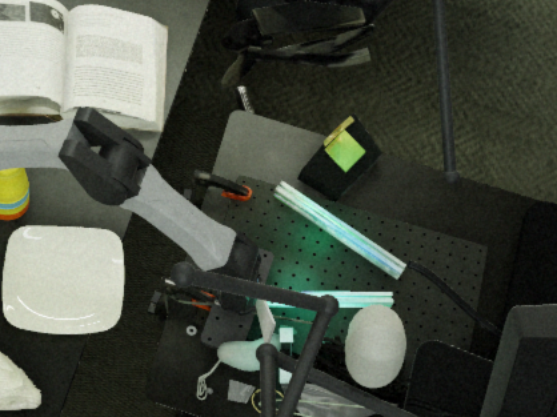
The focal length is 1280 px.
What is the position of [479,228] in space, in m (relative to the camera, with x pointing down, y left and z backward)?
(0.036, -0.354, -2.299)

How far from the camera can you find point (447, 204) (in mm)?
2313

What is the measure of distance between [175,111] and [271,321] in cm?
150.7

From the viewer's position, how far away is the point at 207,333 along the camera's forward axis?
6.749 ft

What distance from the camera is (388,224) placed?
2.259m

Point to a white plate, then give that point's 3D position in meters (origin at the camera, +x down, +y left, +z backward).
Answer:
(39, 296), at (0.153, 0.417, -2.204)

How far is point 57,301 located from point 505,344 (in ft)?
2.493

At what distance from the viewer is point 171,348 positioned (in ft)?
6.824

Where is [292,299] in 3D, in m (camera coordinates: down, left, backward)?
(0.125, -0.019, -1.762)

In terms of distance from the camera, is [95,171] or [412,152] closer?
[95,171]

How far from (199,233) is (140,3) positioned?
0.797 metres

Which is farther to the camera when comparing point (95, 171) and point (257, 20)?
point (257, 20)

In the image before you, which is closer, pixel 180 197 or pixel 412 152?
pixel 180 197

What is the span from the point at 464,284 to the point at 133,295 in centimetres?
106.3

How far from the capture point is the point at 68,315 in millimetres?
2194

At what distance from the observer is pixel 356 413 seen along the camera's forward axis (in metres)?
2.066

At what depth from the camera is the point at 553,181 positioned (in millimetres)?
3413

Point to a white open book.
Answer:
(113, 63)

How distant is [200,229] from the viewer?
193.5 centimetres
